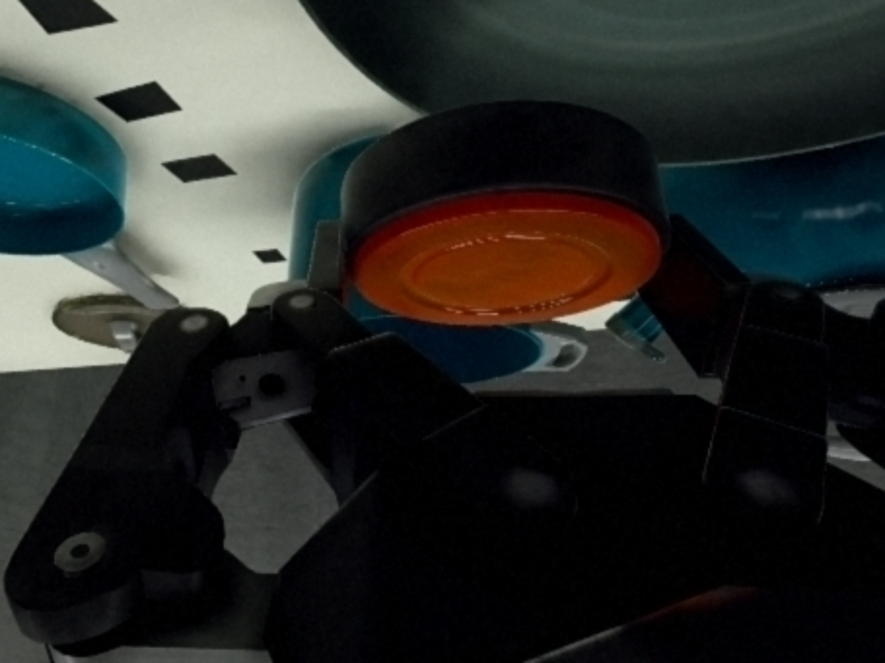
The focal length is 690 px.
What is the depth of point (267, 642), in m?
0.074
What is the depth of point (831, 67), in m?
0.221
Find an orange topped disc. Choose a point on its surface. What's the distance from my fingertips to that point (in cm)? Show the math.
Where the fingertips would meet: at (491, 242), depth ≈ 17.4 cm
Orange topped disc: at (541, 174), depth ≈ 12.5 cm
Forward = object depth − fingertip depth = 12.5 − 17.4 = -4.9 cm
Right of the fingertips ≈ 0.0 cm
Down from the fingertips ≈ -1.1 cm
Distance = √(forward² + right² + down²) = √((-4.9)² + 0.0² + (-1.1)²) = 5.0 cm
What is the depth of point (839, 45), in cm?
21.8
